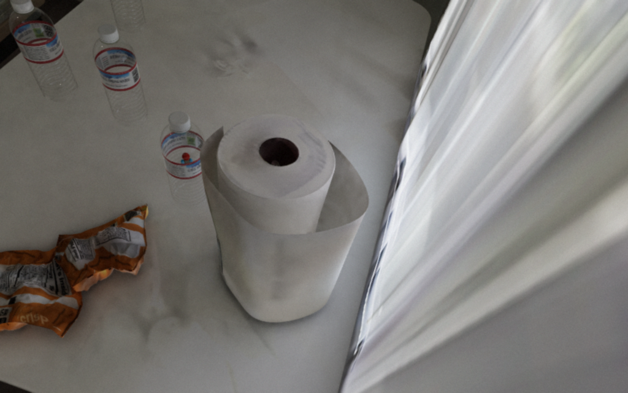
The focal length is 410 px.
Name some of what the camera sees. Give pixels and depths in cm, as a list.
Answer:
- orange snack bag (107, 244): 59.6 cm
- white paper towel roll (297, 206): 42.7 cm
- water bottle (51, 66): 72.3 cm

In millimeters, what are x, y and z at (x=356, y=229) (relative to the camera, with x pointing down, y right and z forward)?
(35, 45, 445)

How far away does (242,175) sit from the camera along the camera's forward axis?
0.420 m

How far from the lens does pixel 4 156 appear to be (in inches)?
28.01

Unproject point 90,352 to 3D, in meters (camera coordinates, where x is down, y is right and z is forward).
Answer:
(0.213, -0.306, 0.568)

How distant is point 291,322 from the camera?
2.084ft

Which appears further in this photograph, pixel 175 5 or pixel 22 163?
pixel 175 5

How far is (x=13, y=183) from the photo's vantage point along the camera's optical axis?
2.253 ft

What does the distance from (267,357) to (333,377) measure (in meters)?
0.101

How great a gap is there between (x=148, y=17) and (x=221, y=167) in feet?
2.414

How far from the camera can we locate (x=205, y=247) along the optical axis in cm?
67.9

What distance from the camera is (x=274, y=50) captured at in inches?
38.63

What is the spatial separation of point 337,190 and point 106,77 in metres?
0.450

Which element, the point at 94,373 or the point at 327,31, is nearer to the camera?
the point at 94,373

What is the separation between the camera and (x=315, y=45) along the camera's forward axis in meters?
1.016

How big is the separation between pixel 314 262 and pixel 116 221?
1.226 ft

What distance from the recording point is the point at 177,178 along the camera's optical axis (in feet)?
2.061

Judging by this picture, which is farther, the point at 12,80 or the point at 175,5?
the point at 175,5
